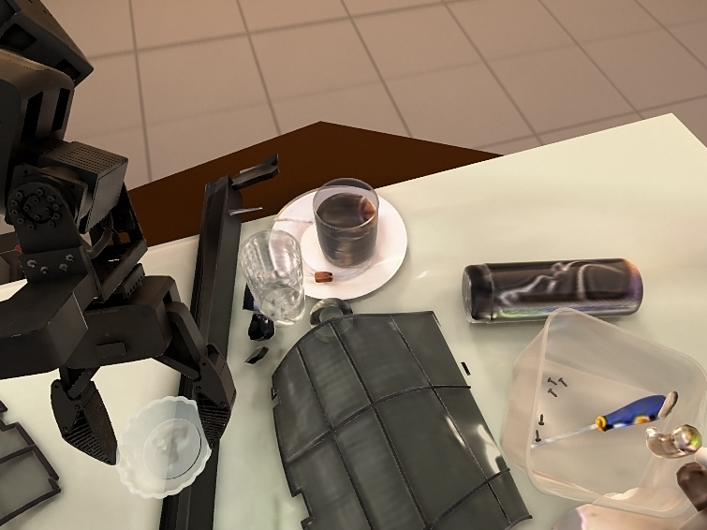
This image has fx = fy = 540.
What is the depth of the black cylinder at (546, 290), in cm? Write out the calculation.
True size ≈ 21.8 cm
Opposite edges: (461, 294), (643, 286)
Apparent size = √((643 - 461)² + (294 - 286)²) = 182 px
Distance = focal length · true size / apparent size = 540 · 21.8 / 182 = 64.7 cm
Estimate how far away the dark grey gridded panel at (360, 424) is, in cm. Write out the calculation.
True size ≈ 23.4 cm
Opposite edges: (275, 428), (484, 419)
Apparent size = √((484 - 275)² + (428 - 419)²) = 209 px
Distance = focal length · true size / apparent size = 540 · 23.4 / 209 = 60.5 cm
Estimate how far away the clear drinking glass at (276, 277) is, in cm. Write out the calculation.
True size ≈ 6.5 cm
Opposite edges: (250, 290), (302, 266)
Apparent size = √((302 - 250)² + (290 - 266)²) = 57 px
Distance = focal length · true size / apparent size = 540 · 6.5 / 57 = 61.6 cm
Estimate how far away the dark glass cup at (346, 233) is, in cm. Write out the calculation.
True size ≈ 11.8 cm
Opposite edges: (346, 177), (346, 266)
Apparent size = 266 - 177 = 89 px
Distance = focal length · true size / apparent size = 540 · 11.8 / 89 = 71.6 cm
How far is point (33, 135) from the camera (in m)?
0.366
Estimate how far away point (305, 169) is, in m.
1.185
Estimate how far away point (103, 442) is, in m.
0.458
